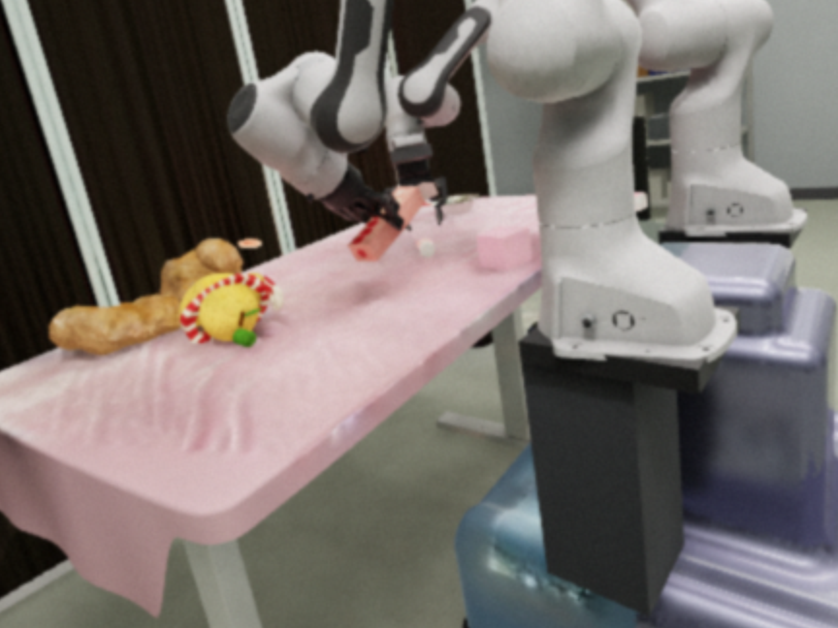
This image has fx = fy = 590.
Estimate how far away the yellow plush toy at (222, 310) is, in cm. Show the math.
Real size ≈ 13.5 cm
Opposite edges: (180, 310), (265, 310)
Apparent size = 265 − 180 = 85 px
Depth = focal length × real size ÷ apparent size = 590 × 13.5 ÷ 85 = 93.7 cm
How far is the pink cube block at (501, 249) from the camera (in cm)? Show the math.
Real size ≈ 10.0 cm
Opposite edges: (477, 249), (531, 249)
Apparent size = 531 − 477 = 54 px
Depth = focal length × real size ÷ apparent size = 590 × 10.0 ÷ 54 = 109.3 cm
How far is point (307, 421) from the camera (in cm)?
66.0
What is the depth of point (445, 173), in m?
2.96
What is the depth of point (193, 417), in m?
0.71
